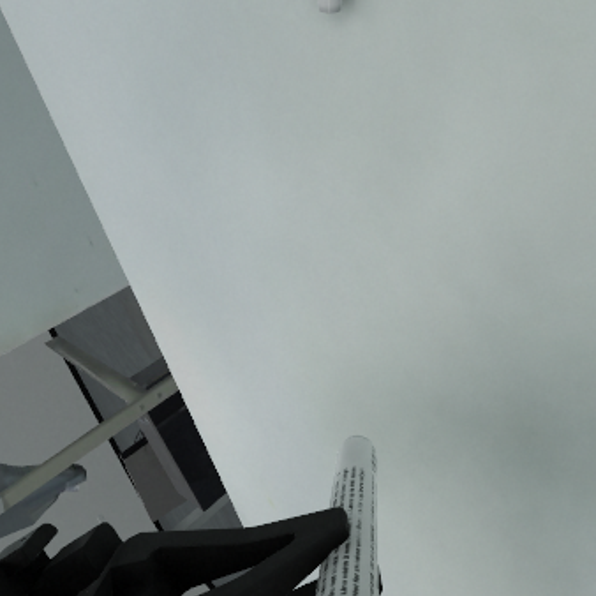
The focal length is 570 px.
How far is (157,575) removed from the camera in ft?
0.640

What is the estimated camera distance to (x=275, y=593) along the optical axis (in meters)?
0.163

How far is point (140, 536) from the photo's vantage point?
21.0 cm

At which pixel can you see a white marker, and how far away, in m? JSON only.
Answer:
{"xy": [358, 487], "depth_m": 0.199}

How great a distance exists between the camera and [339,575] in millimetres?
156
